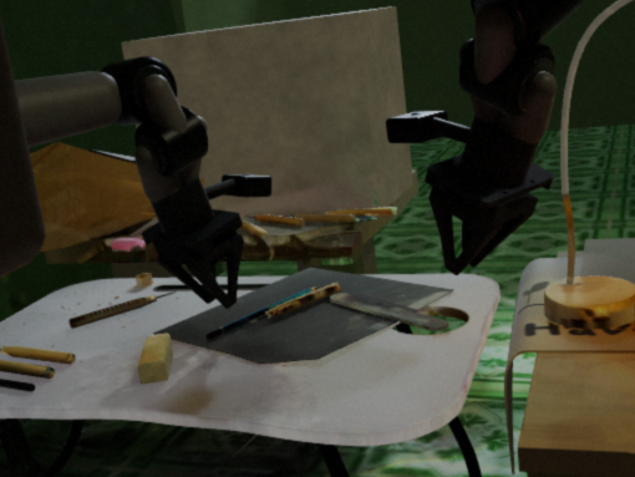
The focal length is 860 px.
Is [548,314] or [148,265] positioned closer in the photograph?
[548,314]

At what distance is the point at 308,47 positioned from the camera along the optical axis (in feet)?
4.16

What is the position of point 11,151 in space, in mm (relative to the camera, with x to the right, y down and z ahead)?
(-170, -48, 473)

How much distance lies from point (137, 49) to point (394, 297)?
2.127 feet

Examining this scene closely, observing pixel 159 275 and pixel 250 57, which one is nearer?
pixel 250 57

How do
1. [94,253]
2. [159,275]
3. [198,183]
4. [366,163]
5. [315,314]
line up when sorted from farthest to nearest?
[159,275] → [94,253] → [366,163] → [315,314] → [198,183]

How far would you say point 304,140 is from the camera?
131.2 centimetres

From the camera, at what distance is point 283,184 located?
1.35m

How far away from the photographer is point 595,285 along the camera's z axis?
930mm

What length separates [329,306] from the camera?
3.254ft

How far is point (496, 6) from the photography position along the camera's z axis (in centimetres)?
60.0

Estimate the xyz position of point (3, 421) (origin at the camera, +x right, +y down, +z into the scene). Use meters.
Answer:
(-0.449, 0.262, 1.219)

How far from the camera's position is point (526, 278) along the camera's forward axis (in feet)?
3.56

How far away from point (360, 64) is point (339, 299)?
412 millimetres

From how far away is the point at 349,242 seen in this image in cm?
123.9

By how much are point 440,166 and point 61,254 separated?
87.5 centimetres

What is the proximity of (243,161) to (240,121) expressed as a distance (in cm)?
6.4
